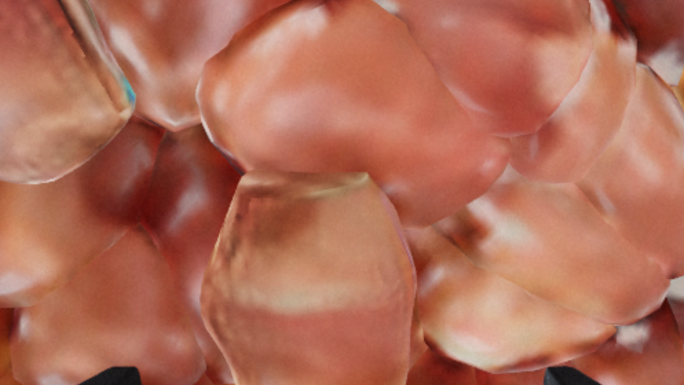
Input: What depth would a depth sensor at the camera report for the pink orange meat chunk at pixel x=326, y=279 (inches)?
Output: 3.8 in
Input: What depth would a depth sensor at the camera report for pixel x=476, y=189 (inches)?
Output: 3.8 in
Input: What depth would a depth sensor at the camera report for pixel x=40, y=340 (inches)?
Output: 4.4 in
Input: What depth would a depth sensor at the camera report for pixel x=152, y=48 (inches)?
Output: 4.1 in
